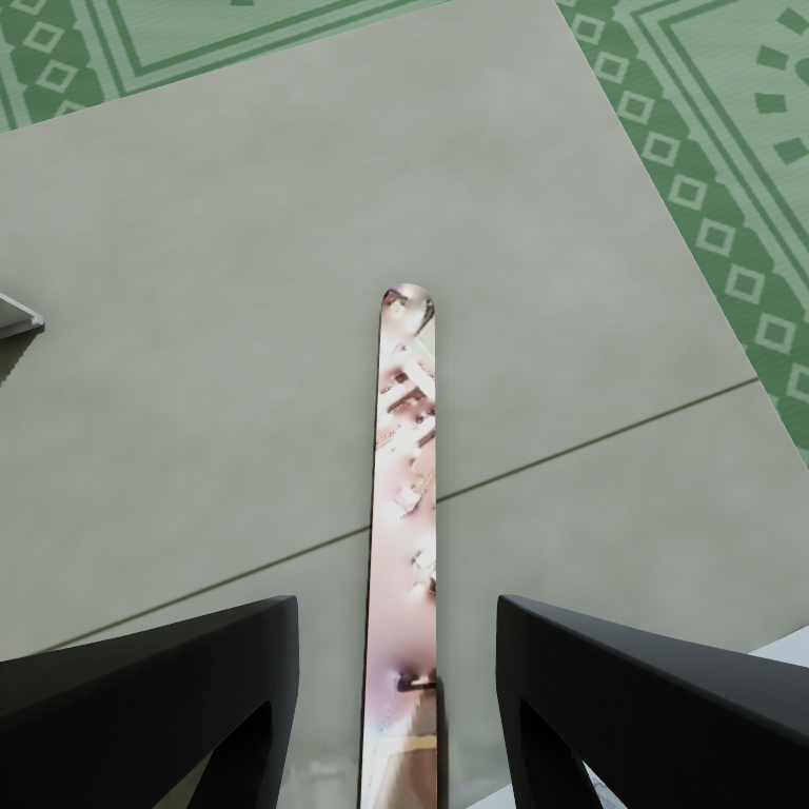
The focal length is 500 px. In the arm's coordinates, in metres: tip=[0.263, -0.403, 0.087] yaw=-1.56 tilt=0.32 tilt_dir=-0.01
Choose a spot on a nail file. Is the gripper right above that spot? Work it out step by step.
Nail file: pixel (407, 709)
Where the gripper would land: (398, 602)
Offset right in the picture: about 0.002 m
Offset up in the picture: about -0.019 m
Picture right, in the arm's axes = (cos(yaw), sin(yaw)) = (cos(-1.56), sin(-1.56)) = (0.011, -1.000)
Picture up, in the arm's axes = (-sin(yaw), cos(yaw)) = (1.000, 0.011)
Move = offset right * picture right + offset up * picture up = 0.002 * (0.011, -1.000) + (-0.019) * (1.000, 0.011) = (-0.019, -0.002) m
New position = tip + move = (0.263, -0.403) + (-0.019, -0.002) = (0.244, -0.405) m
Distance to move = sqrt((-0.019)^2 + (-0.002)^2) = 0.019 m
Lined up (within 0.02 m)? 0.019 < 0.02, so yes
